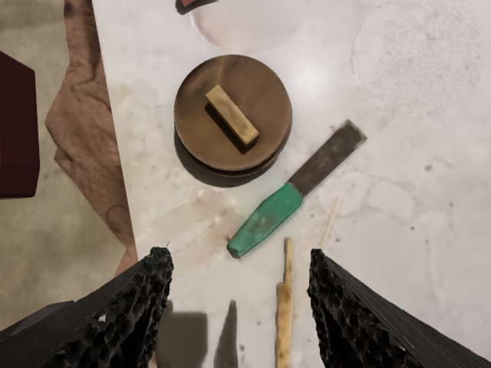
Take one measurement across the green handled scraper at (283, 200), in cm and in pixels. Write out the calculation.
Real size ≈ 18.0 cm
Endpoints: (231, 251), (359, 129)
Size in the image = √((359 − 231)² + (251 − 129)²) = 177 px
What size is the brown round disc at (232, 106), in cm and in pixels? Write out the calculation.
Real size ≈ 11.4 cm
Endpoints: (232, 54), (232, 177)
Size in the image = 177 − 54 = 123 px
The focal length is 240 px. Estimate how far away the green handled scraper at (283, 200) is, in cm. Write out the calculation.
Depth = focal length × real size / size in the image = 240 × 18.0 / 177 = 24.4 cm
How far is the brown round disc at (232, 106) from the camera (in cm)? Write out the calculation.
Depth = focal length × real size / size in the image = 240 × 11.4 / 123 = 22.2 cm
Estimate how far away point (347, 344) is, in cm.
7.2
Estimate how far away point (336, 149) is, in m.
0.244
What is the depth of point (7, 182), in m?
0.368
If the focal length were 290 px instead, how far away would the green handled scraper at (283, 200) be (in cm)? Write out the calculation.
Depth = focal length × real size / size in the image = 290 × 18.0 / 177 = 29.5 cm
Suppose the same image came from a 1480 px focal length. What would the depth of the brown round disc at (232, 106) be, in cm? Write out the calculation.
Depth = focal length × real size / size in the image = 1480 × 11.4 / 123 = 137.2 cm
